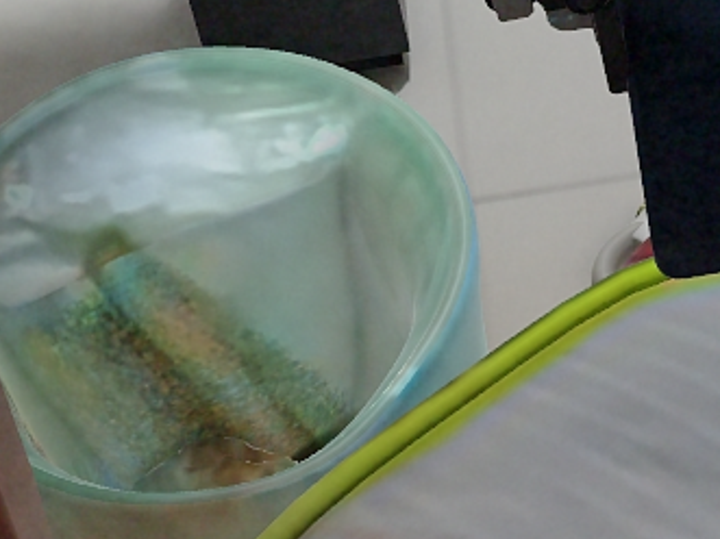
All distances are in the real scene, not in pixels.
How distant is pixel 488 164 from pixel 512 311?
0.104 metres

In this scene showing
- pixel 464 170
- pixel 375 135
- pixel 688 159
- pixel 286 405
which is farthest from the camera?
pixel 464 170

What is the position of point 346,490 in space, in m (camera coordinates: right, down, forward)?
(-0.004, 0.076, 1.228)

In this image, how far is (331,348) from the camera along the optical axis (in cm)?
174.1

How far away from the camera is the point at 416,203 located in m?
1.619

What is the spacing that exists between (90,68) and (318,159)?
1.292 feet

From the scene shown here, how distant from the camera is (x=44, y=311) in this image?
5.390 feet

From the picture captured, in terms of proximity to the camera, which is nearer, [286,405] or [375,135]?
[375,135]

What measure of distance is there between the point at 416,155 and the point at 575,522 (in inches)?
17.68

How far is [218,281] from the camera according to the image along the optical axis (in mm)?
1671

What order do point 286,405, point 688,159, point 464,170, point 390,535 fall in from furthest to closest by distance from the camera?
point 464,170 > point 286,405 > point 390,535 > point 688,159

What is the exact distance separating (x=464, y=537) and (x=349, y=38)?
779 mm

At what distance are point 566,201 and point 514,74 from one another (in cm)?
9.8

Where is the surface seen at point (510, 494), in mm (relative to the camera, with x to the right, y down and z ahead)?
(51, 76, 1210)

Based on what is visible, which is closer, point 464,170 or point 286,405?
point 286,405

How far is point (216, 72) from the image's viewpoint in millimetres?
1669

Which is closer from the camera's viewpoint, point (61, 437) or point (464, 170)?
point (61, 437)

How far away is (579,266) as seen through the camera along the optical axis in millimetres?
1864

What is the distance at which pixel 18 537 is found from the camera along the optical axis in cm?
127.4

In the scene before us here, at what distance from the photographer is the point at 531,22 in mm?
1980

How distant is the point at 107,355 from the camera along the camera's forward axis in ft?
5.517

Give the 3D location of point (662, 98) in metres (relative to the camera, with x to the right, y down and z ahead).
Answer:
(0.082, -0.047, 0.977)

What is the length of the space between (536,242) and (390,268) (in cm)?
23.4
